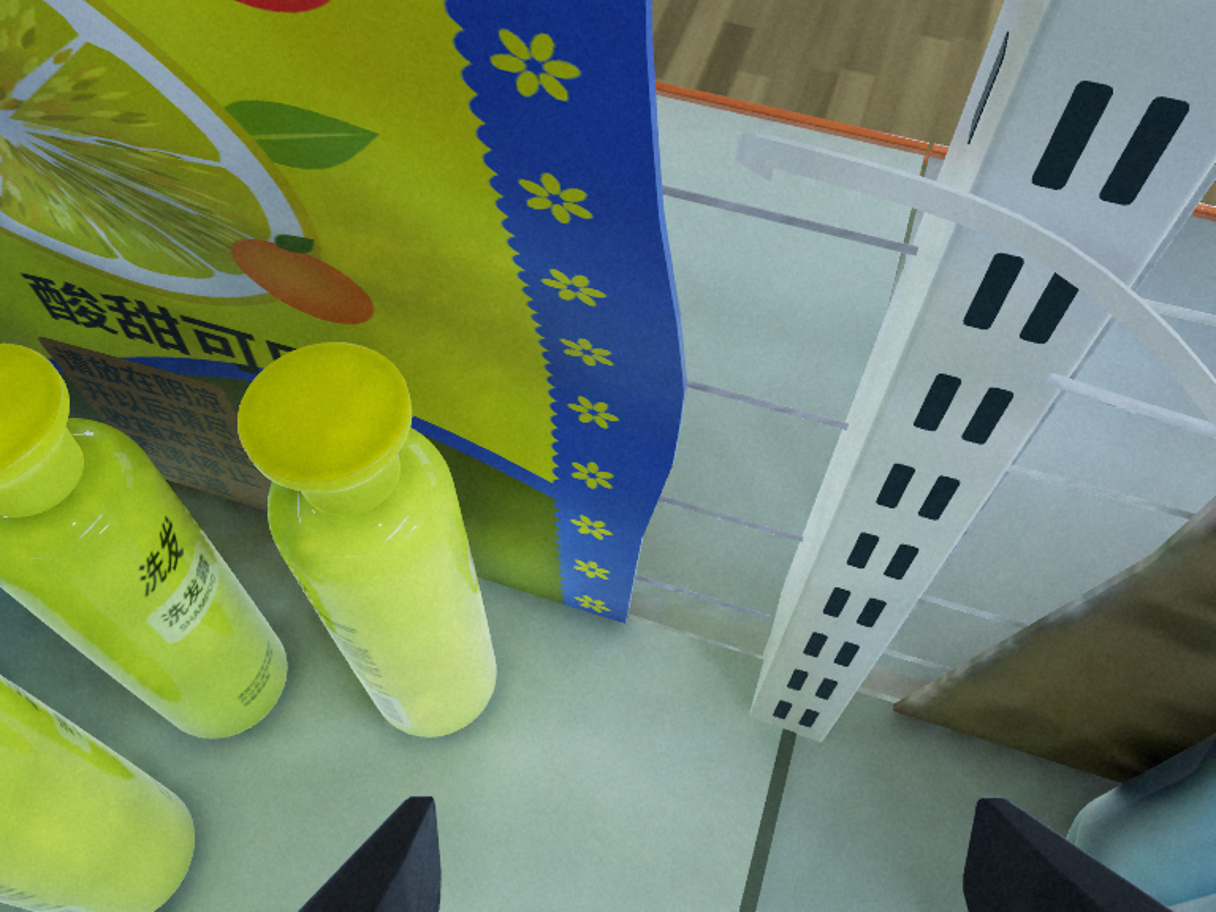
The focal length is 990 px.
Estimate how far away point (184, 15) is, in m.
0.172
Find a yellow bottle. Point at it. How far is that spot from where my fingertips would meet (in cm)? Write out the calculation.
Where the fingertips would meet: at (703, 837), depth ≈ 11.6 cm
Yellow bottle: at (54, 561), depth ≈ 25.3 cm
Ahead = object depth − fingertip depth = 25.3 − 11.6 = 13.7 cm
Right of the fingertips ≈ -15.3 cm
Down from the fingertips ≈ -1.8 cm
Total distance = √(ahead² + right² + down²) = √(13.7² + (-15.3)² + (-1.8)²) = 20.6 cm
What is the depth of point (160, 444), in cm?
40.6
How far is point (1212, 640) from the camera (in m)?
0.279
